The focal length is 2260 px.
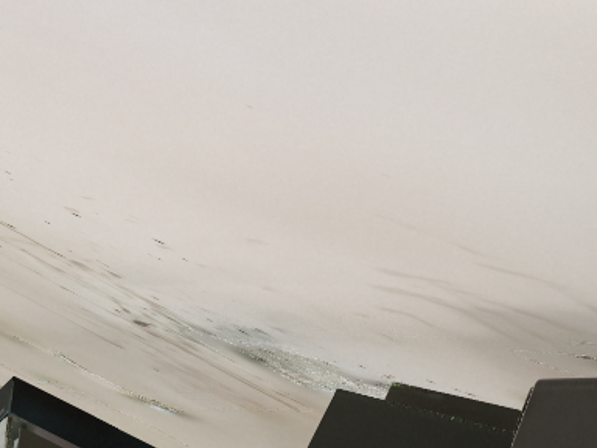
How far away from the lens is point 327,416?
4.834 ft

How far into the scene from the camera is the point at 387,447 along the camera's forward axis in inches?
55.09

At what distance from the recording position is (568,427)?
1058 millimetres

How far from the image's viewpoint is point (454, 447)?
1344 millimetres
